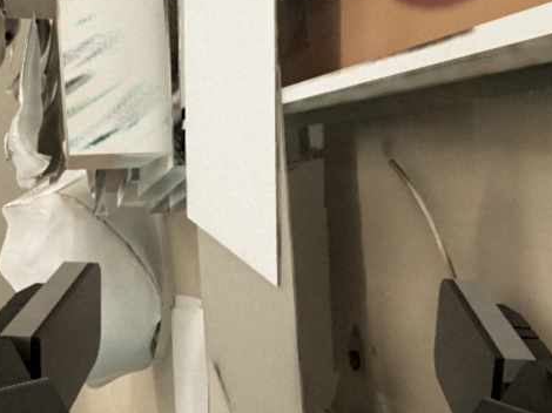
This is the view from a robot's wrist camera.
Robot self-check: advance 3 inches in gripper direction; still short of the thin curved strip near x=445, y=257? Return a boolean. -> False
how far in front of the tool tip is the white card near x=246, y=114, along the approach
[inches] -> 3.8
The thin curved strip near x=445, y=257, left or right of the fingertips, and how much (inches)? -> 1.8 right
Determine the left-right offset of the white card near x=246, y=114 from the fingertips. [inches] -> 0.4 left
